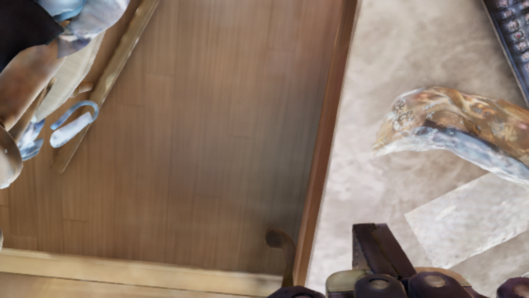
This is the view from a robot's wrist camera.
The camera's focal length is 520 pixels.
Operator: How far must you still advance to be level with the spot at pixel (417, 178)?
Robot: 12.8 inches
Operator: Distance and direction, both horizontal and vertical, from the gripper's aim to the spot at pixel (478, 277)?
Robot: 7.6 inches to the right, 7.6 inches down
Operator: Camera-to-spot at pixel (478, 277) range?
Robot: 21.6 inches
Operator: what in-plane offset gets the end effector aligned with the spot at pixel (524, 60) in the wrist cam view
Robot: 7.2 inches to the right, 1.6 inches up
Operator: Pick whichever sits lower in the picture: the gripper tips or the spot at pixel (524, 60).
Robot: the gripper tips
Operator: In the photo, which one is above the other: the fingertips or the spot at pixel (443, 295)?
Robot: the fingertips
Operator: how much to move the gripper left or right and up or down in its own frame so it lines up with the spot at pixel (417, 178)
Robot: 4.4 inches to the right, 3.0 inches down
